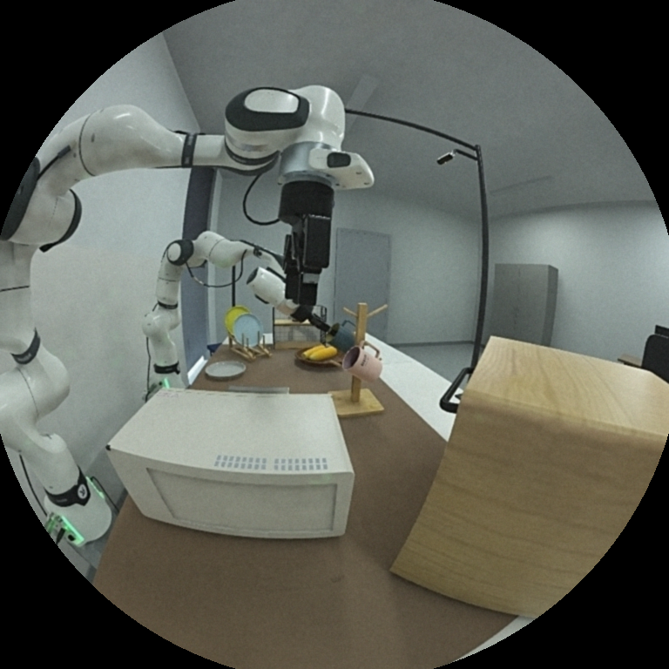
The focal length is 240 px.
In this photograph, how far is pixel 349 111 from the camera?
530mm

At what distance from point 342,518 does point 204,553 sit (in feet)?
0.805

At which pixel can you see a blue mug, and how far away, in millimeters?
[342, 336], 794 millimeters

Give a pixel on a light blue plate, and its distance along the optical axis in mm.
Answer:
(254,324), 1292 mm

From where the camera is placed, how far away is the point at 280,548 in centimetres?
27.8

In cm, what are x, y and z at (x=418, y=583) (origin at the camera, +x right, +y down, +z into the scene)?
(12.2, 36.1, 19.8)

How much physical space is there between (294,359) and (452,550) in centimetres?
111.1

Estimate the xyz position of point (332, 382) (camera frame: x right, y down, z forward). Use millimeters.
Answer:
(-9, 196, 961)

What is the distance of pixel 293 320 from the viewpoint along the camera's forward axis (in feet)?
4.721

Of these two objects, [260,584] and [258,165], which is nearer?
[260,584]

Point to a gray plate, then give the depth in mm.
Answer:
(227, 370), 996 mm

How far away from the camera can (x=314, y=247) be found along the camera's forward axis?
0.244 m

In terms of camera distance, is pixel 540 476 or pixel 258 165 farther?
pixel 258 165

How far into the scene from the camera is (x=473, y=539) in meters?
0.153

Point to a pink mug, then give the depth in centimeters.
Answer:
(368, 363), 67.1 centimeters

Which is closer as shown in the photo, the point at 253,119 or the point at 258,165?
the point at 253,119

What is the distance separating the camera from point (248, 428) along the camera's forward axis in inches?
12.71

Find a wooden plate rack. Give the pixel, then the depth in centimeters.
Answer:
(250, 357), 114.4 centimeters

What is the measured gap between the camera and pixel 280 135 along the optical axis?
23.6 centimetres

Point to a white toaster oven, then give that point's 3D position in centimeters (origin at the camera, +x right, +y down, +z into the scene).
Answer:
(210, 462), at (-15.3, 15.8, 23.9)

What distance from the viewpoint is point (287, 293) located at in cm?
36.0

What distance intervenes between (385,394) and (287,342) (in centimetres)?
81.8

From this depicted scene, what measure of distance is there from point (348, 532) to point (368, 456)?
228 millimetres
